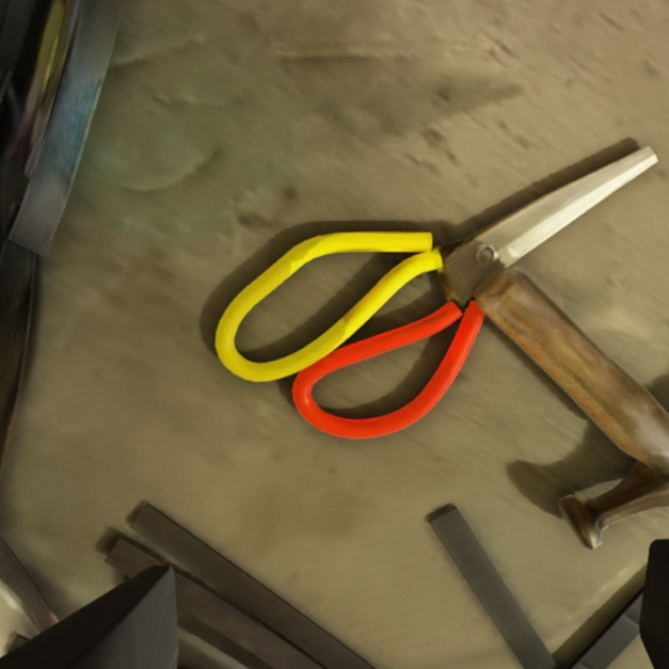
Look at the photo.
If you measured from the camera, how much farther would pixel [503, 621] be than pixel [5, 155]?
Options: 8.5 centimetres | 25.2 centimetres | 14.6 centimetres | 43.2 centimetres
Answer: 8.5 centimetres
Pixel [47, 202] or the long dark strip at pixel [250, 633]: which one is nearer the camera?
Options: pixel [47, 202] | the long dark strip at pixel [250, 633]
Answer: pixel [47, 202]
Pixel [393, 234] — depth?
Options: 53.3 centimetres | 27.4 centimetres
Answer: 27.4 centimetres
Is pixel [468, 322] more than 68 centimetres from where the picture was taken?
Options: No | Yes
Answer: No
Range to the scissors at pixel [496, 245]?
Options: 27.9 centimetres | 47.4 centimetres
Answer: 27.9 centimetres
